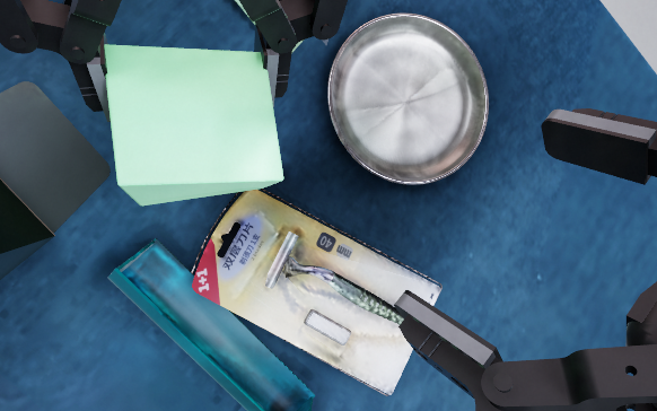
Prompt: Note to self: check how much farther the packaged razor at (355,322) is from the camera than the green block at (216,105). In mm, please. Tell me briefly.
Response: The packaged razor at (355,322) is 166 mm farther back.

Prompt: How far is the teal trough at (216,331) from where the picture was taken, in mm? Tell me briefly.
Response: Roughly 348 mm.

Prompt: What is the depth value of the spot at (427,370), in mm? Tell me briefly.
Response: 389 mm from the camera.

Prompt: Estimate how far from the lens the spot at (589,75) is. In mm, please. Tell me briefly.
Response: Its depth is about 429 mm.

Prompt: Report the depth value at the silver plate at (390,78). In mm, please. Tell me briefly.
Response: Roughly 382 mm from the viewpoint.

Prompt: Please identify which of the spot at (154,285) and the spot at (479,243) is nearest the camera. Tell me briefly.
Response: The spot at (154,285), by the look of it.

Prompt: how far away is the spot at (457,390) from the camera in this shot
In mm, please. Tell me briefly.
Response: About 395 mm.

